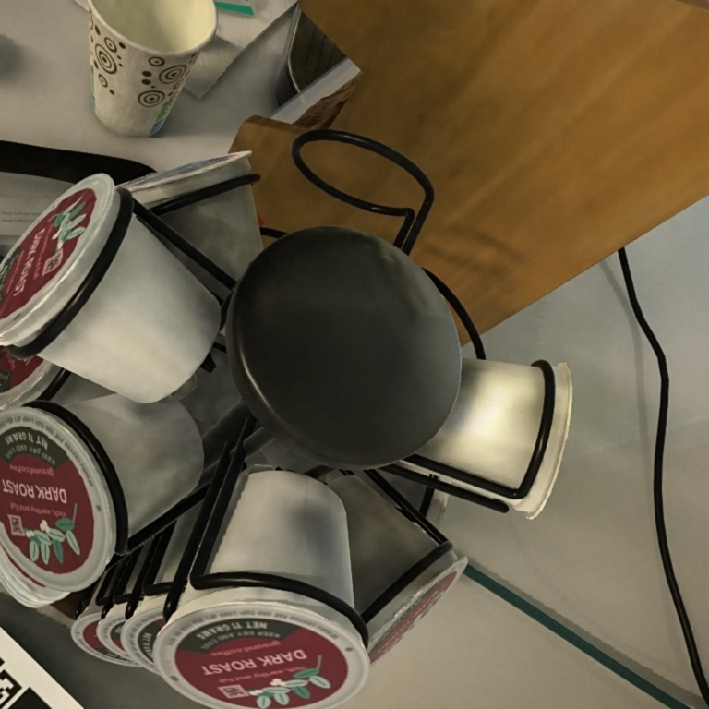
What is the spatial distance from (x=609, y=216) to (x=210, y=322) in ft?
0.611

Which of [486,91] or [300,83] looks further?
[300,83]

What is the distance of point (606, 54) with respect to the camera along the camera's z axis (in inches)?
9.72

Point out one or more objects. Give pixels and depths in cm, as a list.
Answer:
- coffee pod carousel rack [307,373]: 16.5 cm

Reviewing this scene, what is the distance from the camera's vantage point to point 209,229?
0.213 meters

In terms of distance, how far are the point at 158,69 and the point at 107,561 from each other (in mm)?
395

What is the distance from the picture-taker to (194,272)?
218 mm

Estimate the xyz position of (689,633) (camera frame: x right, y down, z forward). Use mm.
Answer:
(298, 249, 615)

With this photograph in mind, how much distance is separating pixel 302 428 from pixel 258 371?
1.7 centimetres

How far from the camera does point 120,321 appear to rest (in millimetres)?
164

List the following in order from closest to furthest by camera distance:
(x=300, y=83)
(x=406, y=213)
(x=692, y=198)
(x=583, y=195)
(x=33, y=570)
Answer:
(x=33, y=570) → (x=406, y=213) → (x=692, y=198) → (x=583, y=195) → (x=300, y=83)

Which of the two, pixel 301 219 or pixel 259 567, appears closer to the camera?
pixel 259 567

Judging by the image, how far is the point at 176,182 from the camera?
8.03 inches

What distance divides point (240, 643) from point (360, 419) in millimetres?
57

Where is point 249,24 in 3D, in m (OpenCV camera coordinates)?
(-0.097, -0.307, 0.641)

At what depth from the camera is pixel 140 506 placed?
0.180 meters

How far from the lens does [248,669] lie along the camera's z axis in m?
0.159

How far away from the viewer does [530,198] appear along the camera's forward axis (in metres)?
0.306
